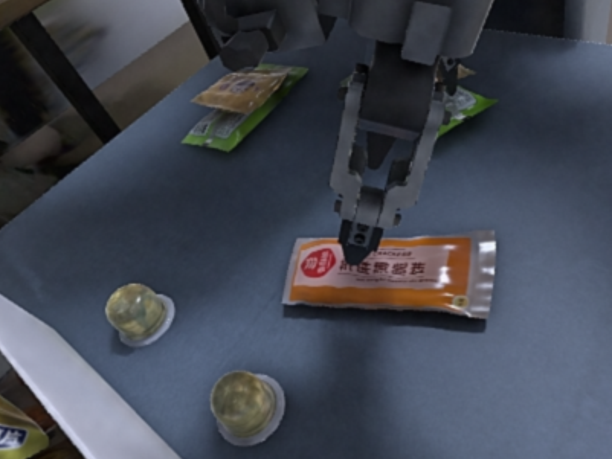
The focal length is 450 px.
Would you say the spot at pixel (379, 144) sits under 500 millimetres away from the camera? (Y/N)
Y

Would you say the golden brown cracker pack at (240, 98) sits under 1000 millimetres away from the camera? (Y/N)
Y

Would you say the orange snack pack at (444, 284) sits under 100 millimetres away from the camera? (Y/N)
N

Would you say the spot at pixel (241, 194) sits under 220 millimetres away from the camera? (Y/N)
N

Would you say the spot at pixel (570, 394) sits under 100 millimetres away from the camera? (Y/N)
N

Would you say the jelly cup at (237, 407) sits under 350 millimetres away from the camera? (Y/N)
Y

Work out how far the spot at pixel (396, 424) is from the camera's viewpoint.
about 263 millimetres

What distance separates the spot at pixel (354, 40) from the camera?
about 573 millimetres

